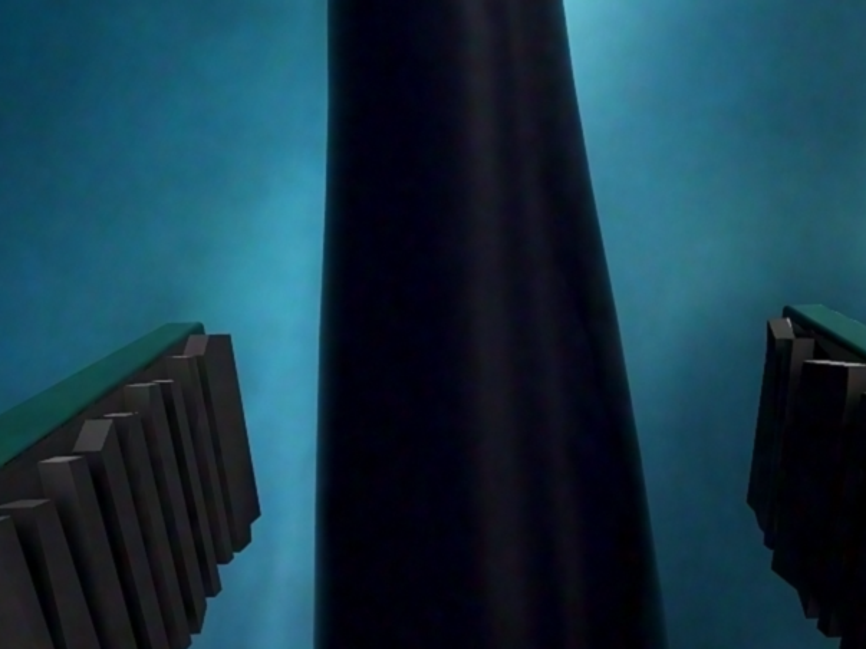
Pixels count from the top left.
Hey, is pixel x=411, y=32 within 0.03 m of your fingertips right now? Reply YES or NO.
NO

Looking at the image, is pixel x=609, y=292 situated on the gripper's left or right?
right

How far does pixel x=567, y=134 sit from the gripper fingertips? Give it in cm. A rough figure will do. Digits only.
4

